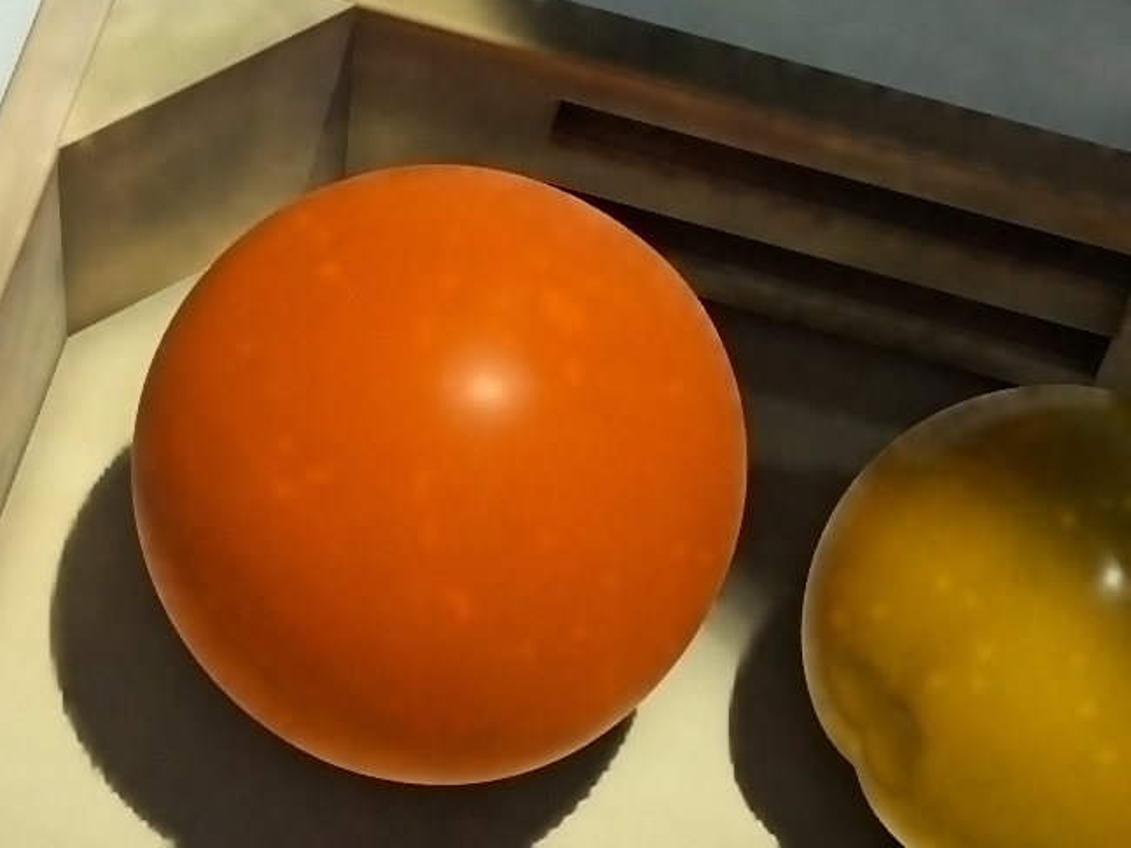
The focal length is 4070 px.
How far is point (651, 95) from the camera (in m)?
0.492
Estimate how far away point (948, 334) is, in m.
0.521
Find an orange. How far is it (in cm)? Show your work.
Position in the image: (415, 444)
Edge pixels: (278, 736), (595, 208)
Size in the image = √((595 − 278)² + (736 − 208)²) = 616 px
True size ≈ 7.0 cm
Depth = focal length × true size / size in the image = 4070 × 7.0 / 616 = 46.2 cm
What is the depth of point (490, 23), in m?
0.492
